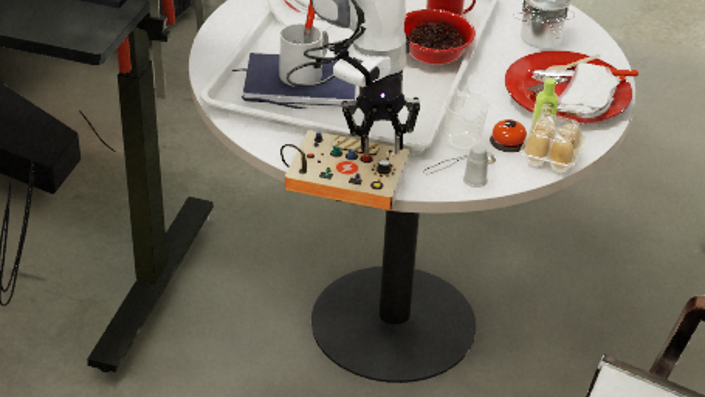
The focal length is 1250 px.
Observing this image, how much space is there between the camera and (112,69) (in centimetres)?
385.4

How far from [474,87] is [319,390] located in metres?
0.80

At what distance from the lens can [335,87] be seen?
244.5 cm

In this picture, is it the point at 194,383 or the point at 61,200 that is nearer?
the point at 194,383

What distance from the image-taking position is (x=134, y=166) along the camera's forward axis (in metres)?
2.79

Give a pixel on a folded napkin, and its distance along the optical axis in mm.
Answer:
(591,101), 2412 mm

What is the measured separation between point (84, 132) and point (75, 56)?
1.32 meters

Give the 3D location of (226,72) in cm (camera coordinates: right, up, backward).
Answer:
(-24.3, 24.6, -247.7)

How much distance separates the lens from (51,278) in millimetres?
3110

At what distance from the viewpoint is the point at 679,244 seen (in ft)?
10.84

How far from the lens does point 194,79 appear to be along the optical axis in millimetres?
2489

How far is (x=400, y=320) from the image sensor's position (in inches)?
117.01

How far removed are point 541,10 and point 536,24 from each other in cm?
3.7

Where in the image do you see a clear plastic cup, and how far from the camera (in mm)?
(464,124), 2293 mm

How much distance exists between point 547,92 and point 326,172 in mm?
452

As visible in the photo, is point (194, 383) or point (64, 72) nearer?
point (194, 383)

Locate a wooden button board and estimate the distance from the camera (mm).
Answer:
(352, 169), 2232 mm

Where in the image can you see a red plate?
[516, 79]

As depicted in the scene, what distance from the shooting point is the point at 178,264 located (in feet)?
10.14

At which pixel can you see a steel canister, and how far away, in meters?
(533, 30), 2.617 meters

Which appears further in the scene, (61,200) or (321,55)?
(61,200)

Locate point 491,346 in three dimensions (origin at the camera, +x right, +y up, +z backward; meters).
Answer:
(0.333, -0.354, -2.975)

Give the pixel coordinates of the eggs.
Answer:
(557, 148)
